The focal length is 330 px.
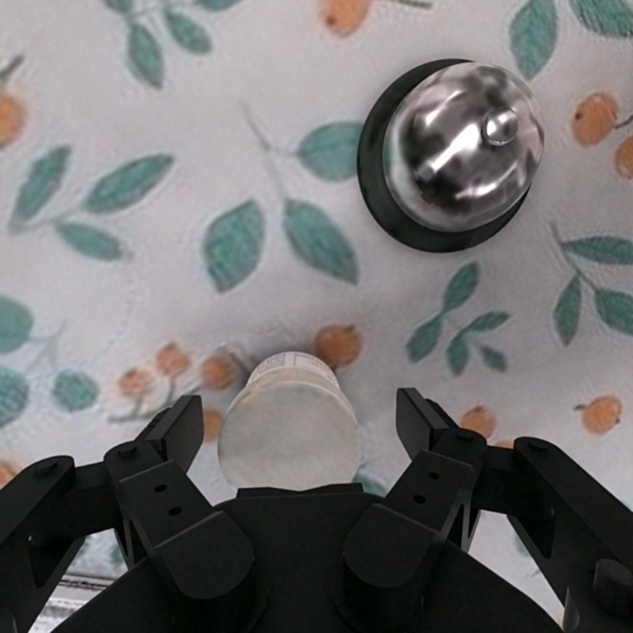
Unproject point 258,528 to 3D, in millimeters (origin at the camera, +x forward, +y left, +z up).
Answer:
(69, 12, -44)

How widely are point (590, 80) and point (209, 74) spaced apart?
6.93 inches

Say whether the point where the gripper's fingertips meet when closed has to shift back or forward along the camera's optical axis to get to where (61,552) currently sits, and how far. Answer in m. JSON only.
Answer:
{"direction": "back", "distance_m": 0.064}

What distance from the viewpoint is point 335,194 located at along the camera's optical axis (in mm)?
159

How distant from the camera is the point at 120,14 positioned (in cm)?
14.2

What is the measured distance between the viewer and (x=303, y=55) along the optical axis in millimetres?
148

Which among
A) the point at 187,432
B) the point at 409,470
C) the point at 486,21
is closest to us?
the point at 409,470

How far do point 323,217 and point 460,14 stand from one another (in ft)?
0.351

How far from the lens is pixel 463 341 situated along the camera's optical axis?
0.175 meters

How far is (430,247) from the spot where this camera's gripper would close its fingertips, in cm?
9.7

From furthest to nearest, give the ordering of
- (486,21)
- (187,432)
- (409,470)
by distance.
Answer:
(486,21), (187,432), (409,470)

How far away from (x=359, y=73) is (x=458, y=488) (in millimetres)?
167

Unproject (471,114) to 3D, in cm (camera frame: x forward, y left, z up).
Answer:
(12.0, -5.6, 7.3)

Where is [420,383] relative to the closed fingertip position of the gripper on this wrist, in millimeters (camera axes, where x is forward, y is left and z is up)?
(28, -62, 5)

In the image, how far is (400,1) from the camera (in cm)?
14.7

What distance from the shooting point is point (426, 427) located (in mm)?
111

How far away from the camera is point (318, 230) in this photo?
0.529 ft

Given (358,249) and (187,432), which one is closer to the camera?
(187,432)

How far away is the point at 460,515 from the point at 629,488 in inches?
7.86

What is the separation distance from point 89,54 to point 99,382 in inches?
5.90

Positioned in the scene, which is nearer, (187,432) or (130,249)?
(187,432)

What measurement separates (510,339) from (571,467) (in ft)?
0.330

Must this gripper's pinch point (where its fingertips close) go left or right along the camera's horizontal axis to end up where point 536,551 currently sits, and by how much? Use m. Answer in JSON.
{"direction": "right", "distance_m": 0.063}

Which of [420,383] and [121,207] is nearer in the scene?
[121,207]

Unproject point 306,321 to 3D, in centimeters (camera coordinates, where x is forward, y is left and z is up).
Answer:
(16.9, 0.5, -0.3)

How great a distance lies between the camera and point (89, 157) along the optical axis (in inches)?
5.95

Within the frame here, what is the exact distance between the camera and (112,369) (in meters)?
0.169
